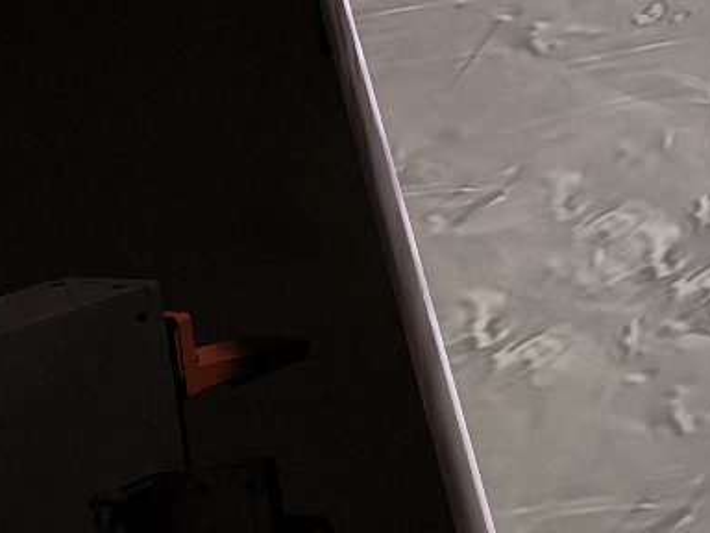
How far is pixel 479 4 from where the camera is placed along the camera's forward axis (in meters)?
1.002

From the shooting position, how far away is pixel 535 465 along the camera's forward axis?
0.793 metres

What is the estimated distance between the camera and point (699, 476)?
0.785m

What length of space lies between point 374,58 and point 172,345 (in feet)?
0.372

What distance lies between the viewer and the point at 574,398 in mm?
816

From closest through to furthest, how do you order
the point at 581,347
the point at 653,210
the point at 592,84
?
the point at 581,347 → the point at 653,210 → the point at 592,84

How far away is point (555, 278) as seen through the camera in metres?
0.865

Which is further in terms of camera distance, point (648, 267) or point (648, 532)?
point (648, 267)

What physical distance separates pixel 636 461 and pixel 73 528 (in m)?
0.238

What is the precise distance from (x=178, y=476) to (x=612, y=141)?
179mm

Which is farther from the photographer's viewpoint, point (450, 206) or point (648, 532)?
point (450, 206)

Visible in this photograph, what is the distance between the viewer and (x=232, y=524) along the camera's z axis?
991mm

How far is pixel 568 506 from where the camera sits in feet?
2.551

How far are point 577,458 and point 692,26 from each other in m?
0.228

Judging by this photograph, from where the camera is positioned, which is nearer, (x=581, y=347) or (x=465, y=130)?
(x=581, y=347)

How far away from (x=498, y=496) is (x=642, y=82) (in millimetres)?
211

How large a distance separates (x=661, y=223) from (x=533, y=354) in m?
0.073

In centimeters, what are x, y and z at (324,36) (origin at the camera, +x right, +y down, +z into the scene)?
(-2.6, -19.9, 274.3)

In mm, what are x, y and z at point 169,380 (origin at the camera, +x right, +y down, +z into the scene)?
(-59, 36, 999)

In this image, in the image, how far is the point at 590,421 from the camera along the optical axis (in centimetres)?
80.7

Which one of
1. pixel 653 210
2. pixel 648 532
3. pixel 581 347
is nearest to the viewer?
pixel 648 532

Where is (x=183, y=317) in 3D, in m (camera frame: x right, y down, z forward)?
(-0.054, 0.016, 1.008)

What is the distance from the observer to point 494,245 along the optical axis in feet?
2.890
